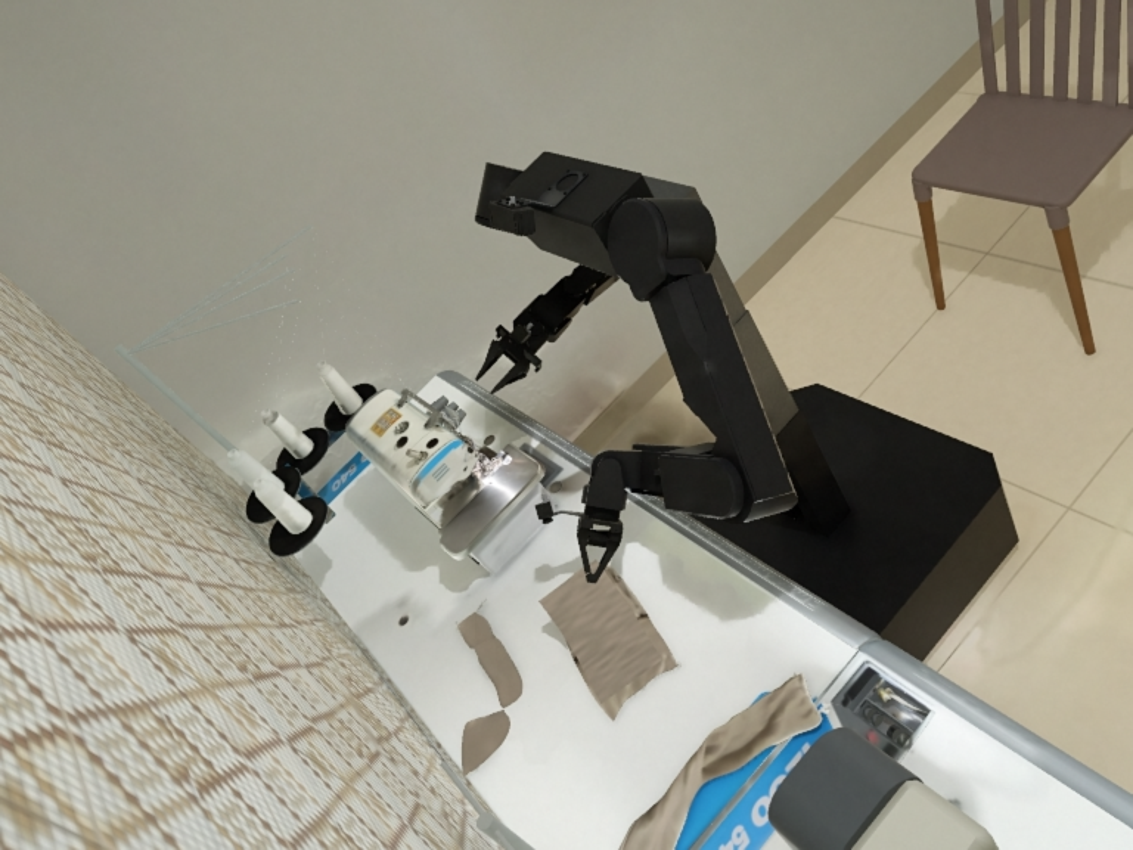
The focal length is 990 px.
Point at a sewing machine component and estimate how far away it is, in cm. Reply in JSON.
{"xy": [515, 487], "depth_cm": 171.0}
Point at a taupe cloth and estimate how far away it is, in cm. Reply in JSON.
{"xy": [788, 716], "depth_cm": 130.7}
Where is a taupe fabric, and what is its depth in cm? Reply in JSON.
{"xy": [474, 639], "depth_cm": 166.4}
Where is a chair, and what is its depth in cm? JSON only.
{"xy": [1026, 170], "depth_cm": 223.3}
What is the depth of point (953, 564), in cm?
201.1
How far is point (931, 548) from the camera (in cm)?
199.8
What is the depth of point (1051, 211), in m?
2.146
